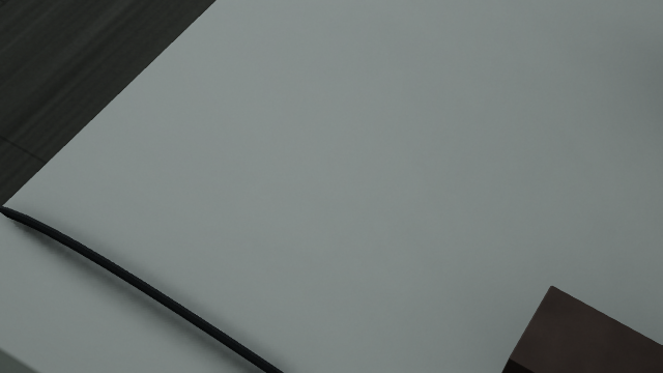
Q1. Range to point x=307, y=107? Use centimetres. Number only.
A1. 75.8

Q2. Compute the depth of point x=431, y=340 in camera coordinates. Use centimetres. Number only.
A2. 66.4

Q3. depth of point x=283, y=349
Use centimetres. Number only.
A3. 64.6

Q4. How far is point x=497, y=233 from point x=51, y=63? Use centimetres. Number only.
A4. 110.4

Q5. How far away does point x=67, y=216 sit from the point where this was shot? Use centimetres. Number only.
A5. 67.9

Q6. Depth reading at point x=51, y=63? Use centimetres. Number only.
A6. 169.5

